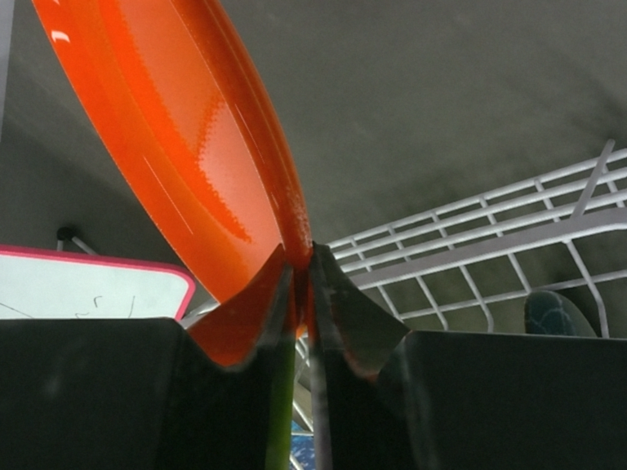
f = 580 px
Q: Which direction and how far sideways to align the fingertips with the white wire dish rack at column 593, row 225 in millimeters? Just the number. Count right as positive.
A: +89
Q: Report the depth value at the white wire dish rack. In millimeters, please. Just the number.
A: 178
